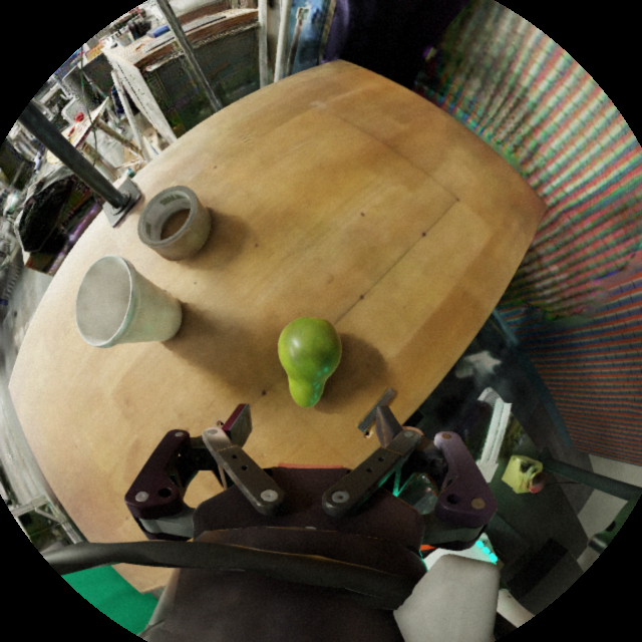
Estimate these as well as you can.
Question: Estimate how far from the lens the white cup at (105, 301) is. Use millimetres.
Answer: 208 millimetres

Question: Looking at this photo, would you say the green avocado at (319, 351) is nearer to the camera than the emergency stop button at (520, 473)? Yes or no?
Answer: yes

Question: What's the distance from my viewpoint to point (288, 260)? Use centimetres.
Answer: 29.8 centimetres

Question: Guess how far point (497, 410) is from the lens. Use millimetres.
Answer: 357 millimetres

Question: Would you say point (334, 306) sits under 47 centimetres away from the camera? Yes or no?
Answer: yes

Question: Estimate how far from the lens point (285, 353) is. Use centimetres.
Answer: 23.0 centimetres

